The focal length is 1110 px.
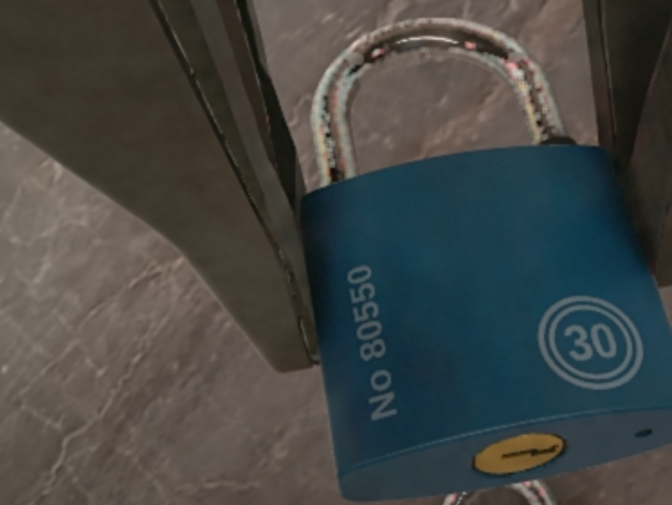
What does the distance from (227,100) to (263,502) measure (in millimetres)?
178

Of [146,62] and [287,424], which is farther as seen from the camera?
[287,424]

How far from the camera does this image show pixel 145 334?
27.0 cm

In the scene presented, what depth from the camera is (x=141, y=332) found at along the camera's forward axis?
27.1 centimetres

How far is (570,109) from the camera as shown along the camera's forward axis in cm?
24.5

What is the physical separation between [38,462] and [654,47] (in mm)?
197

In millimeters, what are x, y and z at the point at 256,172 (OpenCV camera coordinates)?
(-6, -6, 89)

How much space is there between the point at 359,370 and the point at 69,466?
0.171 m

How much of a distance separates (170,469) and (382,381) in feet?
0.507

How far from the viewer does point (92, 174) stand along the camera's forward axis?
0.279ft

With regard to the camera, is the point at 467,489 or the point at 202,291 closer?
the point at 467,489

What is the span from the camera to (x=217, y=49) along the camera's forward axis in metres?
0.079

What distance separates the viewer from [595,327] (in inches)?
4.42

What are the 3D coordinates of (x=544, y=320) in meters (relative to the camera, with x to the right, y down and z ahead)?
(0.021, 0.007, 0.112)

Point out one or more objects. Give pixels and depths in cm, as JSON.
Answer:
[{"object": "blue padlock", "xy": [422, 273], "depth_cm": 11.7}]

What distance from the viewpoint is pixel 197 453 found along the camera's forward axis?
10.03 inches

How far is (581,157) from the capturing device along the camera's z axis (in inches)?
4.94

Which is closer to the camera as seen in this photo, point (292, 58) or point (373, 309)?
point (373, 309)
